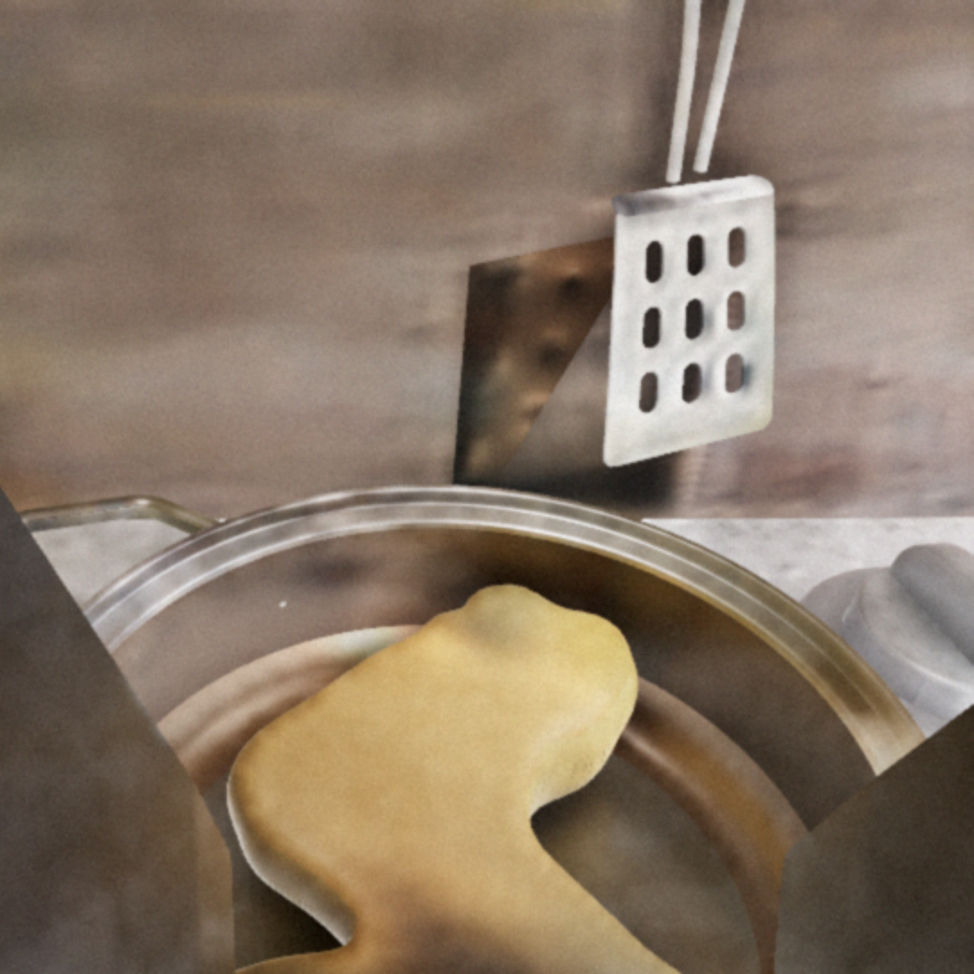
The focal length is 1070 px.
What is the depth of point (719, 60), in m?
0.162
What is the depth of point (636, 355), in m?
0.177
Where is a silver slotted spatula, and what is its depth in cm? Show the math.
Position in the image: (676, 420)
Edge pixels: (688, 185), (688, 448)
Span in the image = 448 - 185 = 263 px
Actual span ≈ 4.3 cm
Distance from the camera = focal length * actual span / span in the image = 1070 * 4.3 / 263 = 17.5 cm
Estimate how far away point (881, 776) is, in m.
0.071
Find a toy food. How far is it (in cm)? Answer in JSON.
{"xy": [409, 800], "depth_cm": 11.7}
